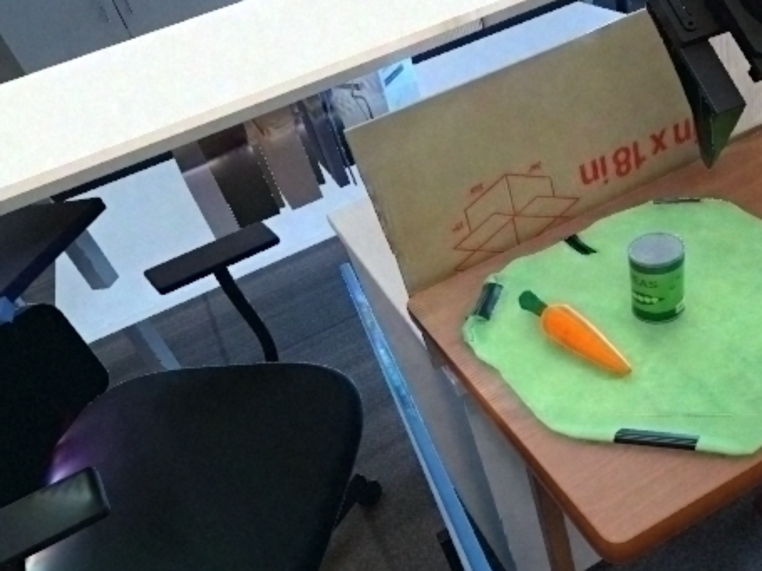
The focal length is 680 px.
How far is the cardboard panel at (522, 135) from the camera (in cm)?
67.2
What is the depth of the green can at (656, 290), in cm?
54.5
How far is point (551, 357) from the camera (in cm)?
55.2
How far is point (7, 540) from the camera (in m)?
0.639
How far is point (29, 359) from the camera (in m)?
0.976
